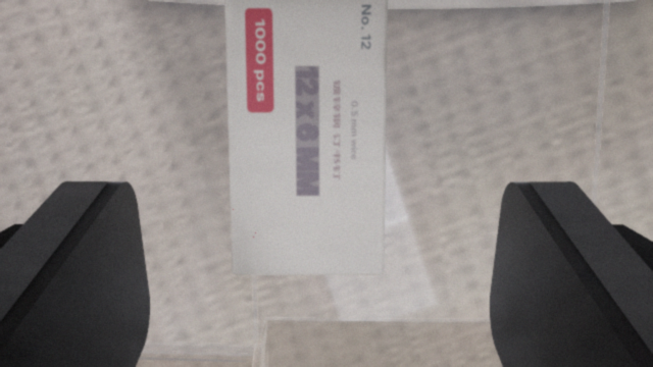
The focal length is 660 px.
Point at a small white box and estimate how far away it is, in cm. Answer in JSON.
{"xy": [297, 206], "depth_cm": 12.7}
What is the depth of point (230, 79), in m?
0.123
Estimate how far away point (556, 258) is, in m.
0.060
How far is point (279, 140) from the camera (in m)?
0.124
